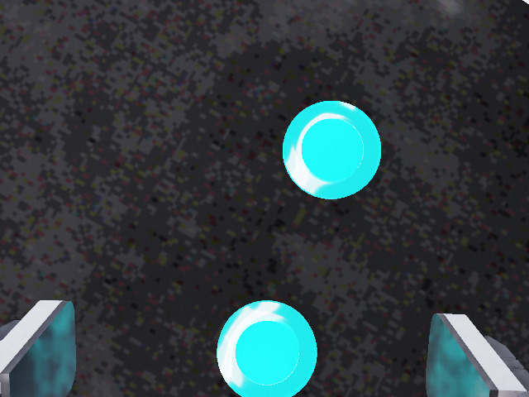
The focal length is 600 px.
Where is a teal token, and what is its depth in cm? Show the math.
Pixel: (269, 349)
Endpoints: (217, 348), (316, 348)
Span in pixels = 316 - 217 = 99 px
Actual span ≈ 2.8 cm
Distance from the camera = focal length × actual span / span in pixels = 600 × 2.8 / 99 = 17.0 cm
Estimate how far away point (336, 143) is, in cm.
17.4
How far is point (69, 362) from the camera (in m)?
0.141
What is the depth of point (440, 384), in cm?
13.6
